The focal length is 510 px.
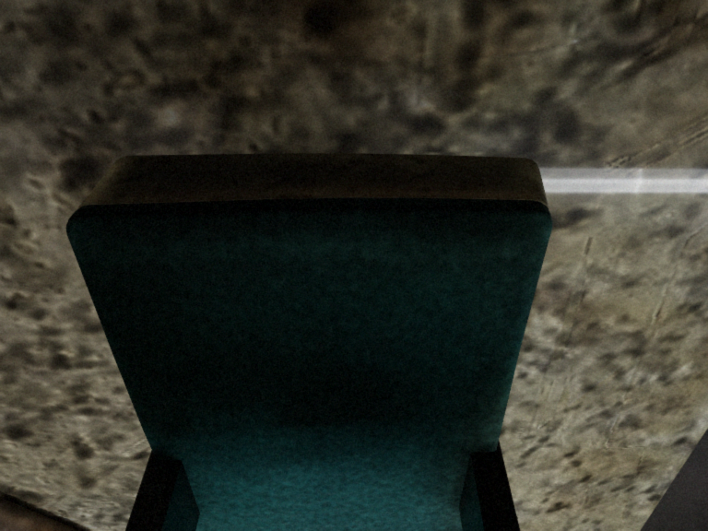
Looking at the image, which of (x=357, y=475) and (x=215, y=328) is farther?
(x=357, y=475)

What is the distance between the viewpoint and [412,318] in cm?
8.4

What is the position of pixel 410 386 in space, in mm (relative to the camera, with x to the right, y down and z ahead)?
(10, 22, 94)

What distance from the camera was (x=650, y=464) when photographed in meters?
0.23

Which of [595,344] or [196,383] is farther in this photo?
[595,344]

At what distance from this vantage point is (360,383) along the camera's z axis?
0.305ft

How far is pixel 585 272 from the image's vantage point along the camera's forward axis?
0.16 metres

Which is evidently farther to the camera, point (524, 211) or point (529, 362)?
point (529, 362)

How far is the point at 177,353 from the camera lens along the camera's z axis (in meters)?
0.09

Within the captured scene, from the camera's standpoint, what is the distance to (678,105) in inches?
5.19

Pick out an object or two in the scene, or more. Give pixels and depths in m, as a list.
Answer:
- sponge (224, 272): 0.077 m

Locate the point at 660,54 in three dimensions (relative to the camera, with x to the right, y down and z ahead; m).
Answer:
(0.075, -0.051, 0.125)

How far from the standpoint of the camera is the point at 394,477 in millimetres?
111

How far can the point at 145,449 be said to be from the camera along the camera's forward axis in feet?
0.74

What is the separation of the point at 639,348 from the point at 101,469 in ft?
0.76

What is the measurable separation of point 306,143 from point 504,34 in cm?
5.6

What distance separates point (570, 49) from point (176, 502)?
13.5cm

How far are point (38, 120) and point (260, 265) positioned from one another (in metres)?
0.10
